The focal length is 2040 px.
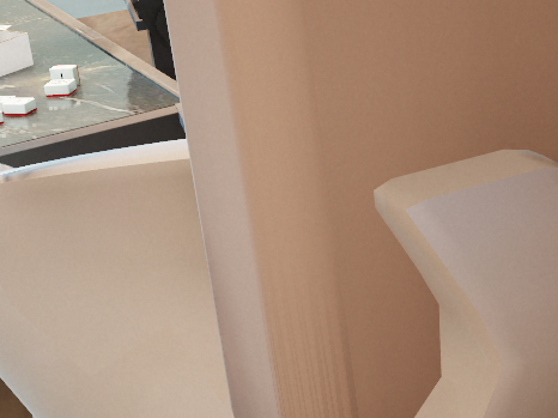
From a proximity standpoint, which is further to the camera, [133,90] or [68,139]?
[133,90]

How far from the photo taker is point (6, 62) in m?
2.32

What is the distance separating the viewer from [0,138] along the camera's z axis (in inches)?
81.35

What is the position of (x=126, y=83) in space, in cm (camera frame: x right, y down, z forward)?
(-16.5, -13.6, 220.2)

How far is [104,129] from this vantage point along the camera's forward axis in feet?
6.68

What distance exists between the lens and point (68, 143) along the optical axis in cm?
202.6

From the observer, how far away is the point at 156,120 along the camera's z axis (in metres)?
2.05

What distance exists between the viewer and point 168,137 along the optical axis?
206.1cm

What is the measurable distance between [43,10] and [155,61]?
0.17 m

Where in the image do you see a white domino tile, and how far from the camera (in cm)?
(14, 108), 213.8 cm

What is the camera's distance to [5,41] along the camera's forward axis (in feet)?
7.59

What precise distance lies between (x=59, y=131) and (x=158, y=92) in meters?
0.14

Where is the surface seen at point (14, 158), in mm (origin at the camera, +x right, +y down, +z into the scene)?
(-261, -50, 2010)

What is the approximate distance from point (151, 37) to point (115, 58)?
0.25 meters

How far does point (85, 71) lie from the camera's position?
2280 millimetres

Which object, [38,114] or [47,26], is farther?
[47,26]

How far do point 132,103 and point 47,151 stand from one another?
13.5 centimetres

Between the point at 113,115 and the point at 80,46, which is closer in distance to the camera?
the point at 113,115
